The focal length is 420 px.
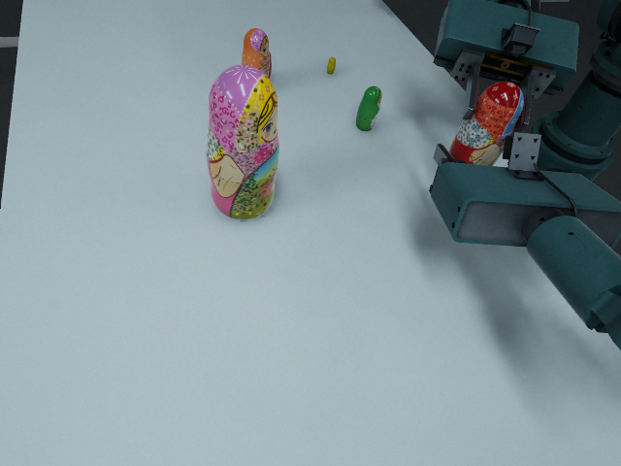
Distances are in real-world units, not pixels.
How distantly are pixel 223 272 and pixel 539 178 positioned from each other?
324 mm

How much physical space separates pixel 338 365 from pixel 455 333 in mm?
132

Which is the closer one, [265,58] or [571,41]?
[571,41]

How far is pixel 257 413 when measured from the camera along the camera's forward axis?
14.38 inches

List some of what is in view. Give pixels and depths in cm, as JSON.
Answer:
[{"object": "green doll", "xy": [370, 102], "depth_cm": 59.2}, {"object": "large pink doll", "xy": [238, 143], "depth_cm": 40.3}, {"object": "orange doll", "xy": [260, 51], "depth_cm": 60.1}]

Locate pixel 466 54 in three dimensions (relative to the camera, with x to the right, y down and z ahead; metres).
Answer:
(0.173, -0.198, 0.469)

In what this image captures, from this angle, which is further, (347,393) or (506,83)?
(506,83)

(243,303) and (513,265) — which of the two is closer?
(243,303)

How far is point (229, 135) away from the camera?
0.398m

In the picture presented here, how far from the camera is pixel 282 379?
1.268 ft

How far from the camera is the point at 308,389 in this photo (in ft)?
1.258

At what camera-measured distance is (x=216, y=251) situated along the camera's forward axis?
1.520 ft

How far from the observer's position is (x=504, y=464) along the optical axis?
366 millimetres

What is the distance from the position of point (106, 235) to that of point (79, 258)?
0.037 metres

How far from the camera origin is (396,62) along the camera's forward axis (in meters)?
0.774

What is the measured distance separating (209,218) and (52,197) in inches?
6.96

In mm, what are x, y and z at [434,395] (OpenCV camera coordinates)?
(116, 153, 396)

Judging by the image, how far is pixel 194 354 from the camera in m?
0.389
